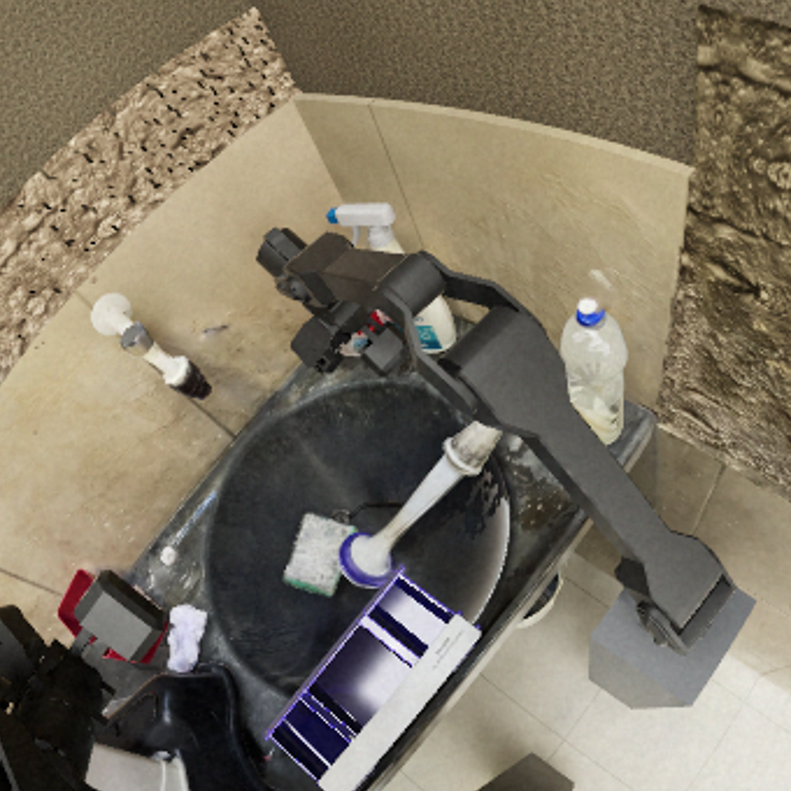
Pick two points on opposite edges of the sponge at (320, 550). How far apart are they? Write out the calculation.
Actual size: about 12.2 cm
Endpoints: (307, 590), (331, 518)
Size in pixels = sqrt((331 - 307)^2 + (590 - 518)^2) = 76 px
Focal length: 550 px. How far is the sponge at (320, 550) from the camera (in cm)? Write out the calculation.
Depth = focal length * actual size / size in pixels = 550 * 12.2 / 76 = 88.3 cm
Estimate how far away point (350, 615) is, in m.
0.81
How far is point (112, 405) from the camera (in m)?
0.59
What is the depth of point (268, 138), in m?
0.56
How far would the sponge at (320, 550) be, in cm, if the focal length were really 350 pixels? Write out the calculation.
Depth = focal length * actual size / size in pixels = 350 * 12.2 / 76 = 56.2 cm
